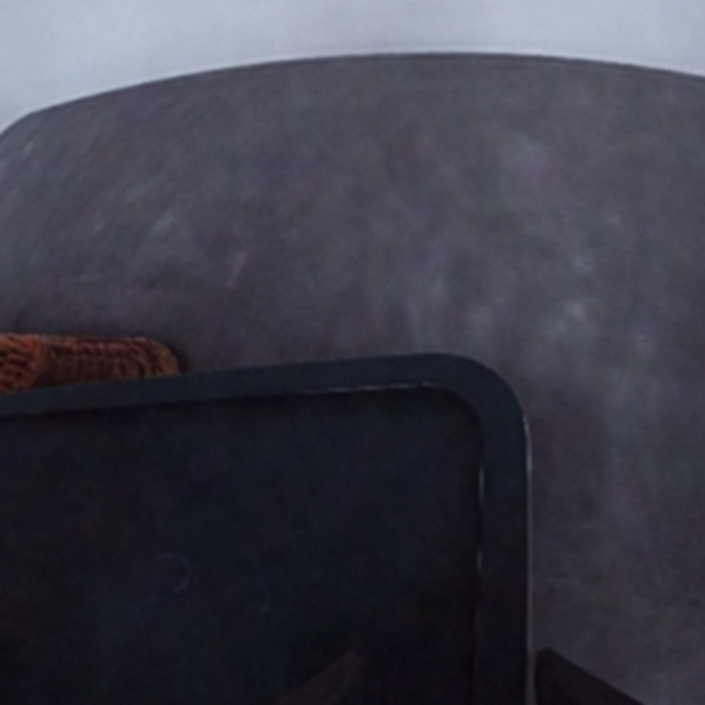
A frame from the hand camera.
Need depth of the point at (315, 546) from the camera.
13.7 cm
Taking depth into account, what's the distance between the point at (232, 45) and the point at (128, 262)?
24.0 cm
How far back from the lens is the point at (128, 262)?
35.3 cm
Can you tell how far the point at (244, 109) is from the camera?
41.9 cm
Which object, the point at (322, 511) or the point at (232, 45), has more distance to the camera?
the point at (232, 45)
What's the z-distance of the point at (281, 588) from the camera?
13.3 cm
